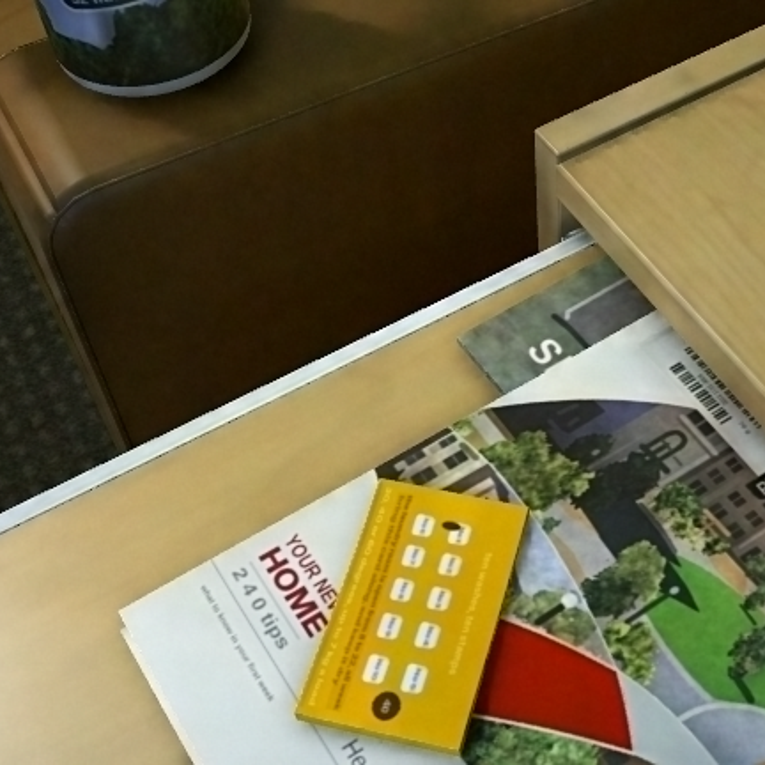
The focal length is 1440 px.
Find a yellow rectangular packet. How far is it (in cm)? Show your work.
Position in the image: (381, 640)
Edges: (340, 592), (493, 636)
Apparent size = √((493 - 340)² + (636 - 592)²) = 159 px
Actual size ≈ 5.2 cm
Depth = focal length × actual size / apparent size = 1440 × 5.2 / 159 = 47.1 cm
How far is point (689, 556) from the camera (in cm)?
46.9
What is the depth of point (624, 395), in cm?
50.7
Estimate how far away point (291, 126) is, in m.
0.613
